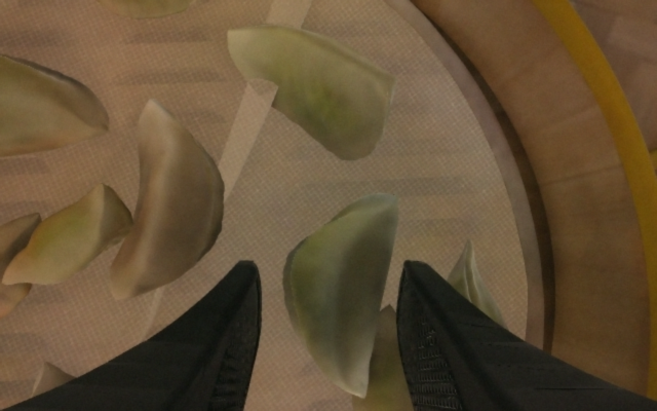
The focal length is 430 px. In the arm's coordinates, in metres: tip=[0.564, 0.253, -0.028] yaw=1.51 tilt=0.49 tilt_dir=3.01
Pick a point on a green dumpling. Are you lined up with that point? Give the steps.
Green dumpling: pixel (307, 81)
Where the gripper would land: (323, 283)
Gap right in the image ≈ -0.007 m
Gap up in the image ≈ 0.060 m
Image right, in the arm's axes = (cos(yaw), sin(yaw)) = (cos(1.51), sin(1.51)) = (0.061, 0.998)
Image up, in the arm's axes = (-sin(yaw), cos(yaw)) = (-0.998, 0.061)
Move = gap right × image right + gap up × image up = -0.007 × (0.061, 0.998) + 0.060 × (-0.998, 0.061) = (-0.060, -0.003) m
Goal = tip + move = (0.564, 0.253) + (-0.060, -0.003) = (0.504, 0.250) m
Distance to move = √((-0.060)² + (-0.003)²) = 0.060 m
Lined up (within 0.02 m)? 0.060 ≥ 0.02, so no
